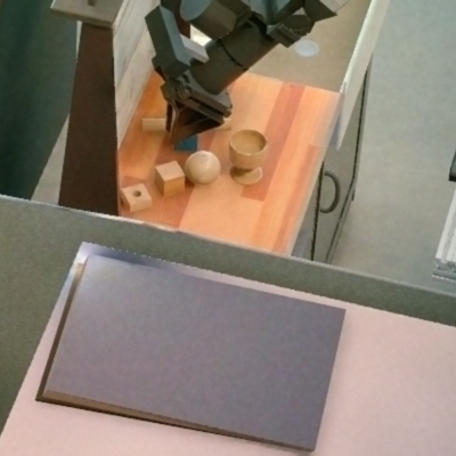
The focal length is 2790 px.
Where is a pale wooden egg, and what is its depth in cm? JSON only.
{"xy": [200, 164], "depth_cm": 349.0}
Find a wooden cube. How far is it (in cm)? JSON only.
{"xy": [168, 179], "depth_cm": 348.2}
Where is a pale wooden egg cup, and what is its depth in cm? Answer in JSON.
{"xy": [244, 163], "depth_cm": 348.8}
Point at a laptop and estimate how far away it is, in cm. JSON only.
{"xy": [110, 318], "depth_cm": 311.9}
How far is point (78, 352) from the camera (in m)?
3.083
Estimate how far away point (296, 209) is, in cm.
349.4
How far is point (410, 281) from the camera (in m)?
4.151
